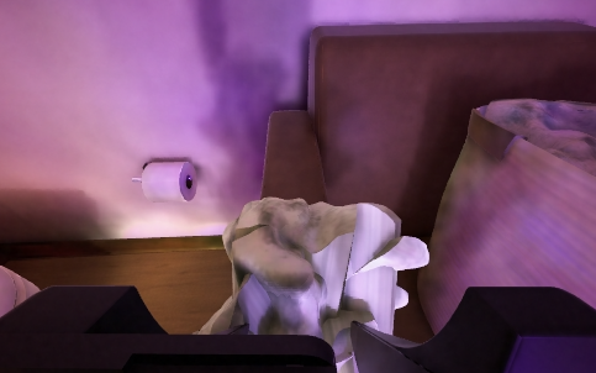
> Please report how much more distance separates the camera from the toilet paper roll at x=167, y=189 than from point x=412, y=289. No need to be exact.
~16 cm
> Camera-to-point x=529, y=36 range? No need to be exact.
~40 cm
> What's the camera-distance offset of point x=558, y=171 beyond point x=311, y=226? No need to be exact.
~4 cm
> Which is closer to where the photo was taken from, point x=463, y=38 or point x=534, y=8?
point x=463, y=38
> What's the range from the camera to point x=158, y=54? No need to be exact.
~51 cm
> Calculate the distance from point x=463, y=38 to point x=534, y=8. No need to be exact.
~25 cm
